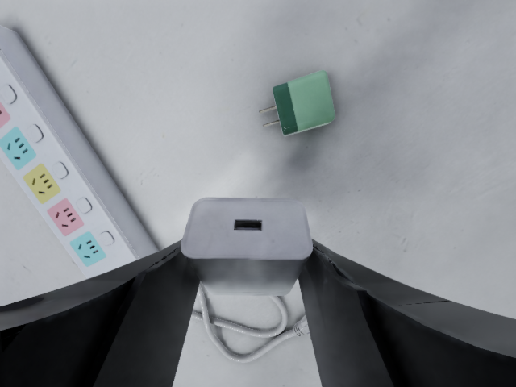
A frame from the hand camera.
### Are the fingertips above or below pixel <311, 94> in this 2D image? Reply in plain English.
In the 2D image, the fingertips are below pixel <311, 94>.

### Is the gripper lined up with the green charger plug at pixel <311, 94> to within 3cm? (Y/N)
N

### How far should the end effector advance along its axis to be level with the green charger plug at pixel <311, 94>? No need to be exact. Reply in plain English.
The fingertips would draw level with the green charger plug at pixel <311, 94> after a forward move of 10cm.

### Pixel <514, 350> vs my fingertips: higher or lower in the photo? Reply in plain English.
Pixel <514, 350> is lower in the photo.

